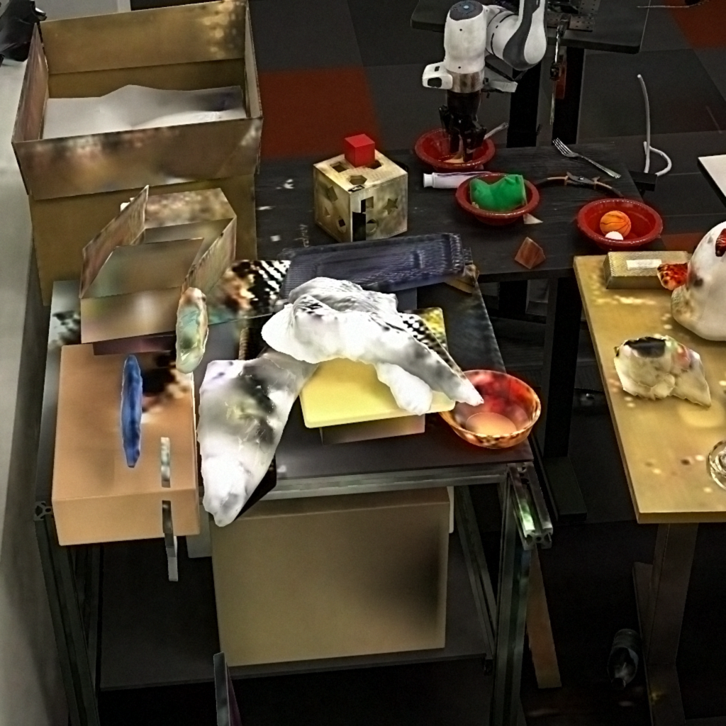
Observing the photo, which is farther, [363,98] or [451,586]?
[363,98]

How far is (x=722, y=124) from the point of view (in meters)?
5.140

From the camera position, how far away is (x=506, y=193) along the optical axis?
3.286 meters

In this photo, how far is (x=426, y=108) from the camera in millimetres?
5236

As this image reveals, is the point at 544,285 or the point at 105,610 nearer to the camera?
the point at 105,610

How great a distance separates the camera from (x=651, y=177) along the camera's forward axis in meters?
4.667

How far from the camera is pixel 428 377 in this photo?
255.3 cm

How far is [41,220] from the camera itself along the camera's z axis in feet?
9.741

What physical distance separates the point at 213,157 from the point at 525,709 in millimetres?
1284

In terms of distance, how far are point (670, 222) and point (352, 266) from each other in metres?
1.976

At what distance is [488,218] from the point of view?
10.797 feet

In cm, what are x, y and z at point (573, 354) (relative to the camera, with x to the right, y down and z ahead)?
(48.2, -2.0, 358.9)

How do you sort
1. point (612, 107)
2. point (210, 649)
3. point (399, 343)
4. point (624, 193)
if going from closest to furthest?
1. point (399, 343)
2. point (210, 649)
3. point (624, 193)
4. point (612, 107)

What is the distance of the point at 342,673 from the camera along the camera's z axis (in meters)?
3.280

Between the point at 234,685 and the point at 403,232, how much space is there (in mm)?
1011

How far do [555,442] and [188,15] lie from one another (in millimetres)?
1322

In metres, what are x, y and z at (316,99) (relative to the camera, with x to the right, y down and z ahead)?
(-0.157, -0.891, 5.292)

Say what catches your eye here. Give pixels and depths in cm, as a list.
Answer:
- wooden shape sorter box (376, 180): 319.3 cm
- white cloth (314, 321): 255.0 cm
- crumpled wrapper (636, 371): 276.6 cm
- pliers (558, 180): 343.6 cm
